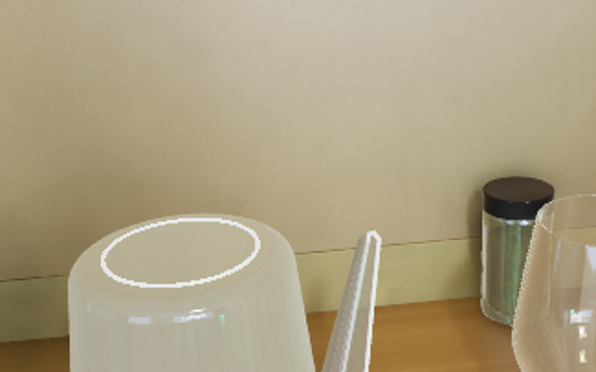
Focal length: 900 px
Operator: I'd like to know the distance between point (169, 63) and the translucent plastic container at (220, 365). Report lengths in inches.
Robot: 9.1
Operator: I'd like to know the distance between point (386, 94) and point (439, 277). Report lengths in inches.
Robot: 5.1
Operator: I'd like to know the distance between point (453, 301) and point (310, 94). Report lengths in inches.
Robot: 6.8
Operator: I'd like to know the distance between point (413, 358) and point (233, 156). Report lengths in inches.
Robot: 6.6
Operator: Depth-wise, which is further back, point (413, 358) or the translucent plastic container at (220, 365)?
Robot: point (413, 358)
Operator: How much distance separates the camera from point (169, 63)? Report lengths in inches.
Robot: 21.6
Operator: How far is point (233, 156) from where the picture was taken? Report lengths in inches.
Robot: 22.4
